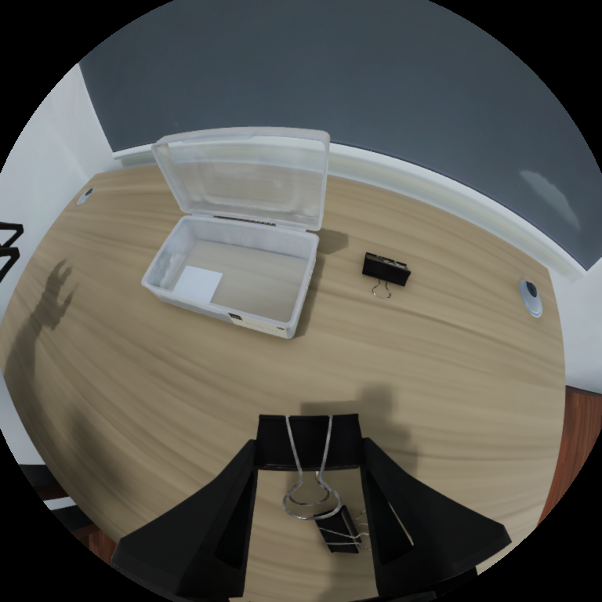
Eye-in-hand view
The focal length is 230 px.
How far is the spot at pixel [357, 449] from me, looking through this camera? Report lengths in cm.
8.4 centimeters
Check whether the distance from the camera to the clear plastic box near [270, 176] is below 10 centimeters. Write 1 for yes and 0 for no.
0
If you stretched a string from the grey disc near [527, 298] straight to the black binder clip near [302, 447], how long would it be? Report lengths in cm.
38.2 centimeters
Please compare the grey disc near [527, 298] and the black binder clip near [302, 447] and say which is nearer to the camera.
the black binder clip
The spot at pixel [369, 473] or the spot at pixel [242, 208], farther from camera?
the spot at pixel [242, 208]
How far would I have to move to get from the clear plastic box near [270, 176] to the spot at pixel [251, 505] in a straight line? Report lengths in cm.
22.6 centimeters
